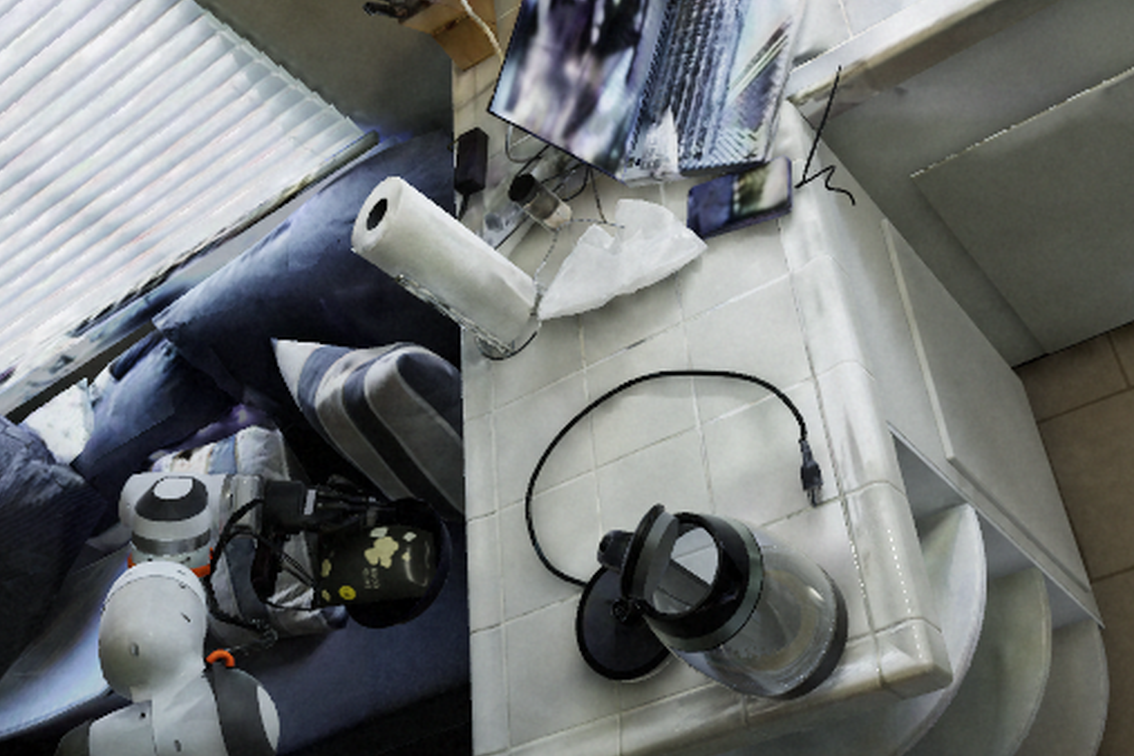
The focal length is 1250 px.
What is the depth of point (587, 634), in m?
1.43
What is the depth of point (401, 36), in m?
2.30
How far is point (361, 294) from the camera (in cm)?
246.4
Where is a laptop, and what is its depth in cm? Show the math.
Pixel: (721, 50)
Edges: (514, 27), (786, 86)
Apparent size = sqrt((786 - 514)^2 + (86 - 27)^2) = 278 px
Real size: about 37.9 cm
Distance = focal length * real size / apparent size = 1250 * 37.9 / 278 = 170.4 cm
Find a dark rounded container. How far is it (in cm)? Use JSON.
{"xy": [385, 616], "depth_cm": 168.8}
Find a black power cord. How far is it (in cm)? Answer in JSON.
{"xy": [810, 470], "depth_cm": 134.5}
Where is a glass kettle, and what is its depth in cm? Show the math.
Pixel: (723, 582)
Edges: (680, 661), (767, 530)
Apparent size = sqrt((767 - 680)^2 + (661 - 530)^2) = 157 px
Real size: about 14.9 cm
Distance = focal length * real size / apparent size = 1250 * 14.9 / 157 = 118.6 cm
